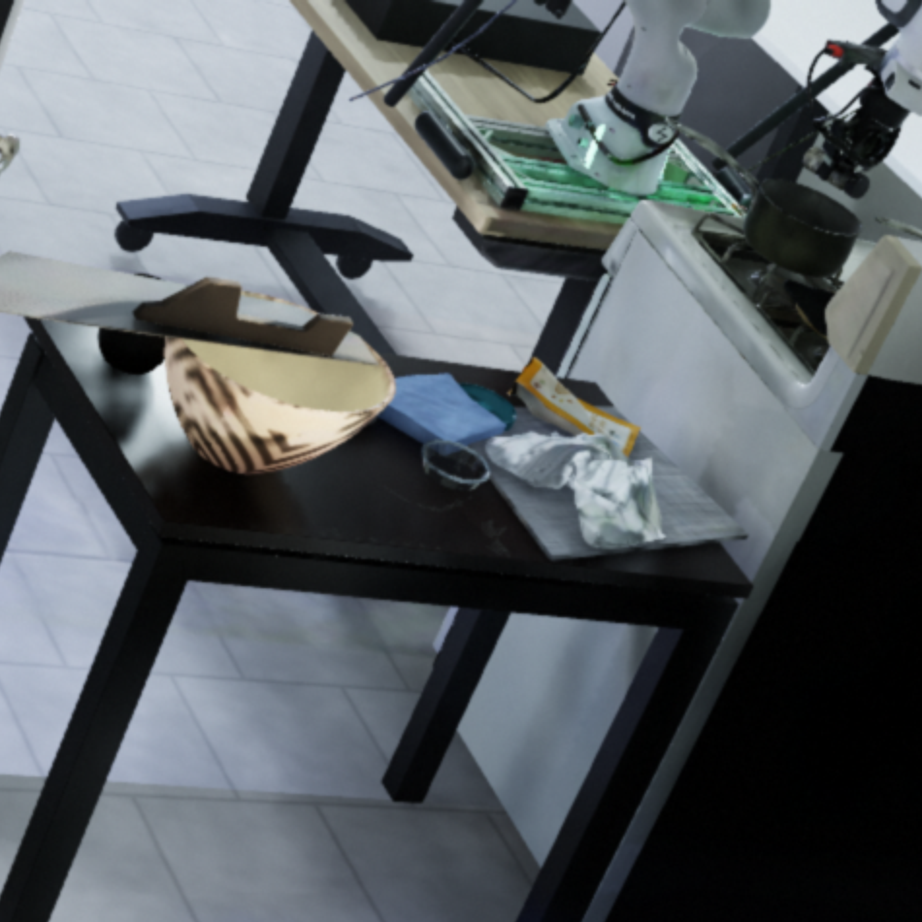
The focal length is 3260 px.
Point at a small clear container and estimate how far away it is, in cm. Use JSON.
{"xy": [445, 470], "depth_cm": 429.3}
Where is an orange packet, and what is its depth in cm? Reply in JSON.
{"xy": [550, 408], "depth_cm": 450.2}
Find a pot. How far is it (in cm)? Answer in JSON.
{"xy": [798, 218], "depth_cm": 493.7}
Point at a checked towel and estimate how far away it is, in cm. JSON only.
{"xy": [602, 501], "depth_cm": 427.3}
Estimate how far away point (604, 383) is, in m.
4.936
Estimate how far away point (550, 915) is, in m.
4.582
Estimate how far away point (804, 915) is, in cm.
501.7
